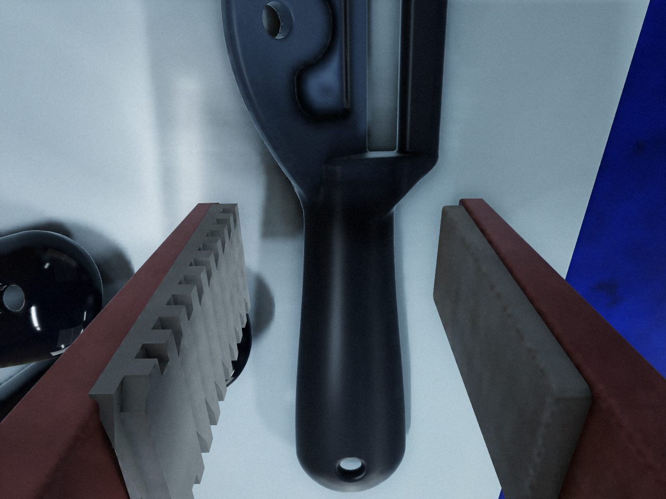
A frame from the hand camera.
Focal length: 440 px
In terms of distance from the camera, does the surface at (262, 463) exceed the surface at (138, 58)? (Y/N)
Y
How far is the surface at (611, 102) from where the picture was taken? Roughly is fine. Write numbers in words.
Eight centimetres
Which one is more in the foreground, the surface at (400, 420) or the surface at (124, 22)?
The surface at (124, 22)
does the surface at (403, 440) exceed 20 centimetres in distance from the camera
(Y/N)
N
Please give distance of the surface at (400, 420) from the surface at (138, 58). Roughly is fine. Write numbers in words.
Nine centimetres
